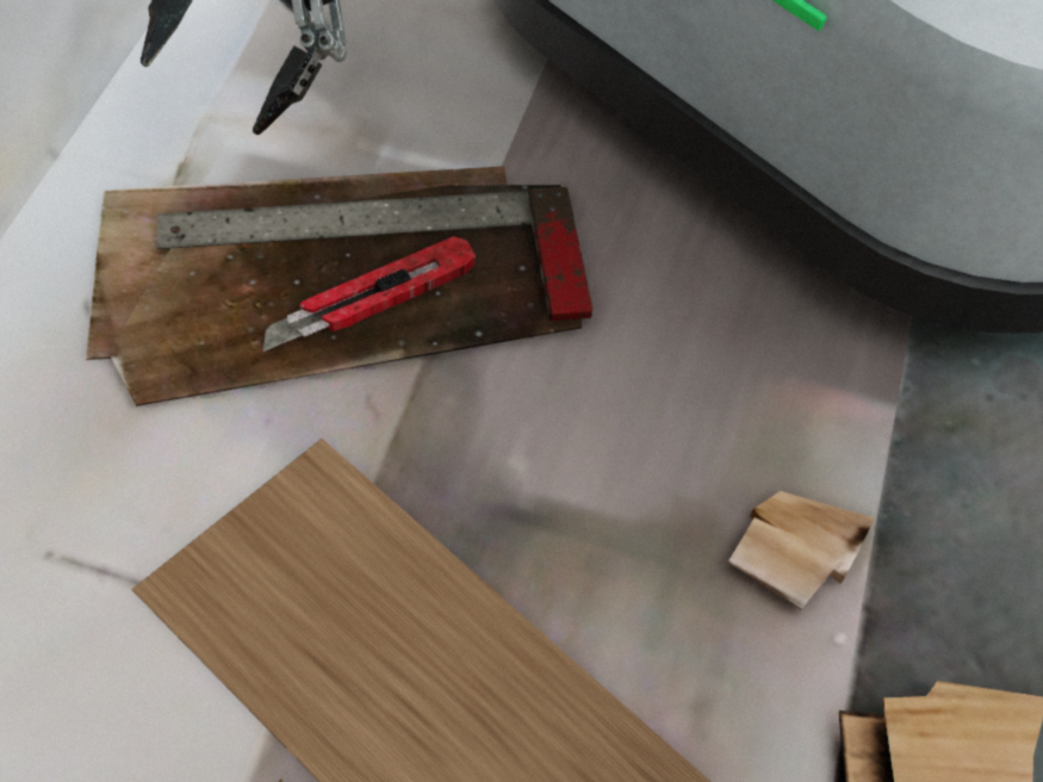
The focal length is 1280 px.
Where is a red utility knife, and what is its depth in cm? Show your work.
Pixel: (349, 305)
Endpoints: (264, 339), (473, 250)
Size in the image = √((473 − 264)² + (339 − 250)²) = 227 px
True size ≈ 16.1 cm
Depth = focal length × true size ÷ size in the image = 1280 × 16.1 ÷ 227 = 90.8 cm
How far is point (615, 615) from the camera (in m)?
0.774
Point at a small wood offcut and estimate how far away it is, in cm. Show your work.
Pixel: (813, 529)
Endpoints: (752, 521), (848, 569)
Size in the image = √((848 − 752)² + (569 − 521)²) = 107 px
True size ≈ 6.4 cm
Depth = focal length × true size ÷ size in the image = 1280 × 6.4 ÷ 107 = 76.6 cm
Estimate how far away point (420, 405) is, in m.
0.851
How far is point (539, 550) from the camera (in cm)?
79.6
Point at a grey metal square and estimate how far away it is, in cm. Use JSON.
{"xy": [552, 244], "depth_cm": 91.0}
